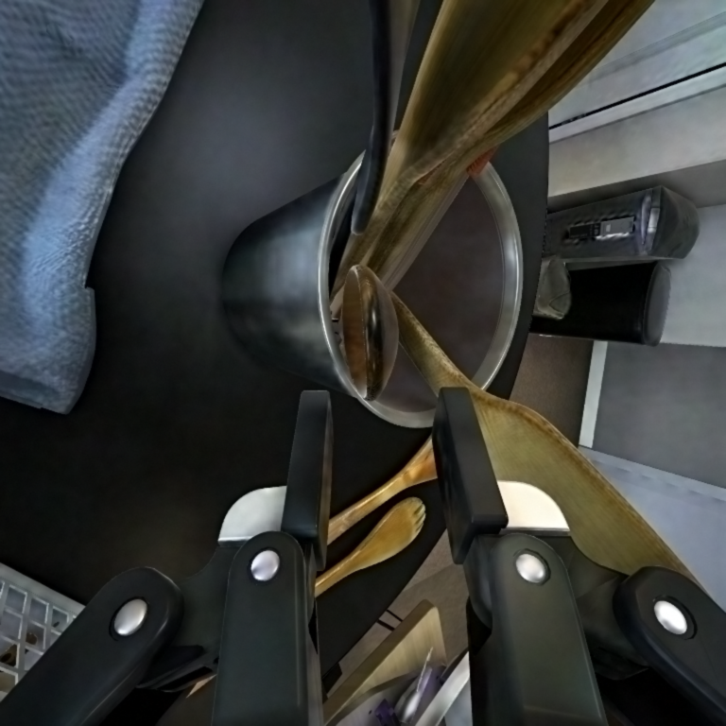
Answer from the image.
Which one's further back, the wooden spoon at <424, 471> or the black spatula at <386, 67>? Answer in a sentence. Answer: Measured from the camera, the farther of the wooden spoon at <424, 471> and the black spatula at <386, 67> is the wooden spoon.
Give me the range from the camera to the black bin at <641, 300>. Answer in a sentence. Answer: The black bin at <641, 300> is at a depth of 1365 millimeters.
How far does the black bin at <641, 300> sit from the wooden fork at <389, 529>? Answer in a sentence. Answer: As the crow flies, the wooden fork at <389, 529> to the black bin at <641, 300> is 1488 millimeters.
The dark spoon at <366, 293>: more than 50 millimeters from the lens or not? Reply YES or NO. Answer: YES.
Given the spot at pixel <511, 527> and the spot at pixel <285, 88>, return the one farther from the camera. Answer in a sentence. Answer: Of the spot at pixel <511, 527> and the spot at pixel <285, 88>, the one sitting further away is the spot at pixel <285, 88>.
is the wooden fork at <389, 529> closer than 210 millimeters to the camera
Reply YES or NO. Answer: NO.
